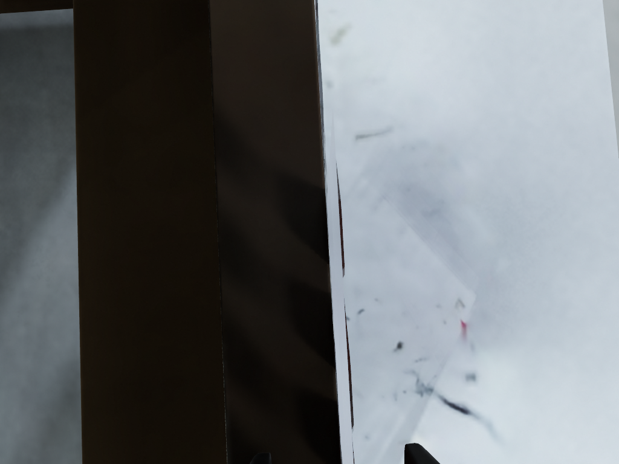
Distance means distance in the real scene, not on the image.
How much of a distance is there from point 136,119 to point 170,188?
3.2 centimetres

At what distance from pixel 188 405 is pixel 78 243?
78mm

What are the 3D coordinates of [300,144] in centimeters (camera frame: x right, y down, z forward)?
(-0.3, -2.6, 14.1)

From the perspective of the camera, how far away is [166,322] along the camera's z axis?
190 millimetres

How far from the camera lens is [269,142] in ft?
0.464

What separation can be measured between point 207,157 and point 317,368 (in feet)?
0.326

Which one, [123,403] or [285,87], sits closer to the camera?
[285,87]

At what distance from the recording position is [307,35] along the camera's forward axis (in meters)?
0.143

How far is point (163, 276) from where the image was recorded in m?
0.192

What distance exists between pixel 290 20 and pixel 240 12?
1.5cm

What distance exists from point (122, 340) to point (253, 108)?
0.109 m

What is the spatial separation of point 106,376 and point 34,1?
103.7 cm

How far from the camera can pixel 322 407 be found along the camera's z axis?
13.6 cm

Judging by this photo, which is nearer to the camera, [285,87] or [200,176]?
[285,87]

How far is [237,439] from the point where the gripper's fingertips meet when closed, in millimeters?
42

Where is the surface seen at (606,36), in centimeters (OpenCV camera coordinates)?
(60.6, -39.9, 98.8)

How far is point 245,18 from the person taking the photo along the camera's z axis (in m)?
0.144

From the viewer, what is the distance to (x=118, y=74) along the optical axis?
198 millimetres

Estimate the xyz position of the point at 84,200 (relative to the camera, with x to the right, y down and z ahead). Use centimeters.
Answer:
(-9.0, -1.3, 19.5)

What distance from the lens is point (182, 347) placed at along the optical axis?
189 mm

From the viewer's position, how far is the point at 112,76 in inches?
7.79

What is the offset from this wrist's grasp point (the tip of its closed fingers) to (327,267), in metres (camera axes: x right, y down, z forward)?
(-0.001, -0.041, 0.035)

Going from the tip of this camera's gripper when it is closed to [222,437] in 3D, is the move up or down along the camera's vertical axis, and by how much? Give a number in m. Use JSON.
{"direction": "down", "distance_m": 0.028}

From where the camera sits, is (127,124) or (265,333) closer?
(265,333)
